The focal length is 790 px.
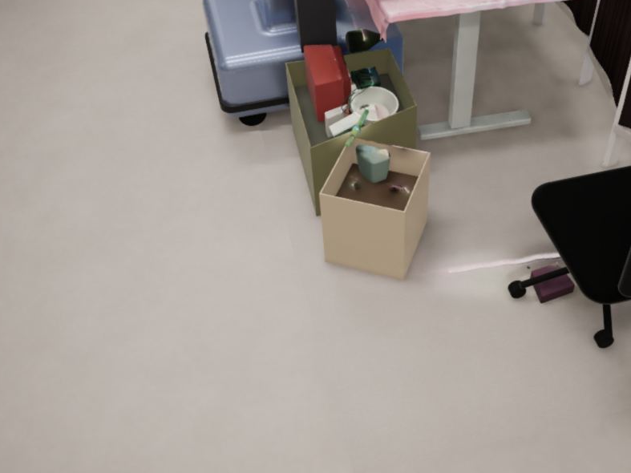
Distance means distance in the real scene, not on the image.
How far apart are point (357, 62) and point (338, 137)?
1.685 ft

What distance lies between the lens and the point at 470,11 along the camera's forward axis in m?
2.61

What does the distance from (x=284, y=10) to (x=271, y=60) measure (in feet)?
0.72

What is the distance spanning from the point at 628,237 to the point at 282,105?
61.81 inches

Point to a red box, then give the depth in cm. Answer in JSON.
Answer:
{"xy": [328, 72], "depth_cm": 289.9}

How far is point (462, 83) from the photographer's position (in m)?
3.04

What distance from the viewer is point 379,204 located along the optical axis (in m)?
2.65

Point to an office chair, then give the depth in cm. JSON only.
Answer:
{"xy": [605, 220], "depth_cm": 219.7}

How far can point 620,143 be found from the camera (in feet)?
9.67

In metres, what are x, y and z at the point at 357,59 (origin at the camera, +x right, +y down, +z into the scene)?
(0.167, -0.694, 3.100)

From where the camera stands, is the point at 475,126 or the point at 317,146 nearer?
the point at 317,146

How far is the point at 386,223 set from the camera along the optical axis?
2523 millimetres

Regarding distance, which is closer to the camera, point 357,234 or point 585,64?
point 357,234

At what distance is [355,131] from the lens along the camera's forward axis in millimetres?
2723

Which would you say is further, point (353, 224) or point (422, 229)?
point (422, 229)

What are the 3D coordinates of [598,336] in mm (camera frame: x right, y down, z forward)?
(886, 312, 2426)

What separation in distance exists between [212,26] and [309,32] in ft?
1.57

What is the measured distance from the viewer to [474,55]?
2951 millimetres

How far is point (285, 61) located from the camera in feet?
10.14
